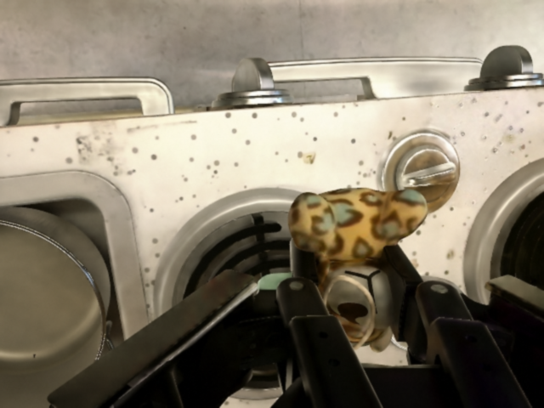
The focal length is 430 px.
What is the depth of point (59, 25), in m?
0.714
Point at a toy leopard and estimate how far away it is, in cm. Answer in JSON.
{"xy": [322, 224], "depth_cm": 14.4}
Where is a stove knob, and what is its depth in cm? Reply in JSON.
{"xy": [432, 177], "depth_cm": 24.8}
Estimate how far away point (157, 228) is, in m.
0.245
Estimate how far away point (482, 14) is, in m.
0.847
